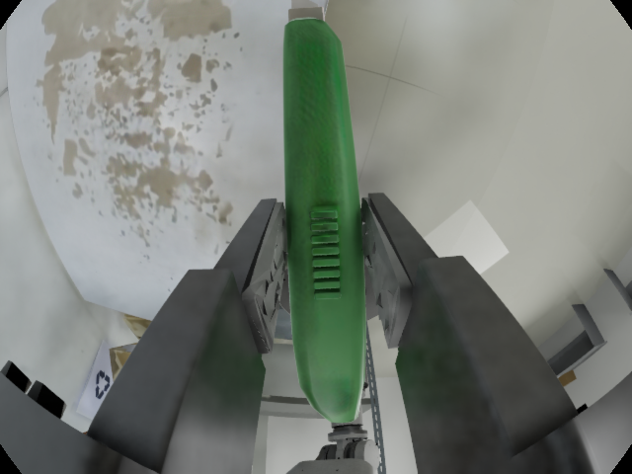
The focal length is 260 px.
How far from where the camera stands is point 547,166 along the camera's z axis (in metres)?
1.034

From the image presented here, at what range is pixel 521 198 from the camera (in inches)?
46.50

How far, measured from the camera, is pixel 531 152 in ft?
3.266

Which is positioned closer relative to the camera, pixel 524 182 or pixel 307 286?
pixel 307 286

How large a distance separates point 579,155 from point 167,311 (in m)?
1.959

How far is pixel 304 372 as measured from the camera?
0.073 meters

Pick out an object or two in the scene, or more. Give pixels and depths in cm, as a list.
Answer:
- green cutter [319,187]: 6.4 cm

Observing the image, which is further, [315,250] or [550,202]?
[550,202]

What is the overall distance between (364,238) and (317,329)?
1.12 inches

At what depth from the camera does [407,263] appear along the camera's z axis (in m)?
0.041

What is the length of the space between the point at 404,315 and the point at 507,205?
1.615 metres

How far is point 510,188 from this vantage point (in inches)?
44.89

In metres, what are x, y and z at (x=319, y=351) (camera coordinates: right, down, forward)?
(0.001, 0.033, 0.071)

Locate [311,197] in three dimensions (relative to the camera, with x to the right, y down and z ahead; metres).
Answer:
(-0.001, -0.010, 0.064)

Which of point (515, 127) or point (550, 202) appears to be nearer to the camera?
point (515, 127)

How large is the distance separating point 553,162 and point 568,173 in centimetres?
21.0

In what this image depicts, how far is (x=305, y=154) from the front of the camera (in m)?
0.062

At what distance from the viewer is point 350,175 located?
6.4cm
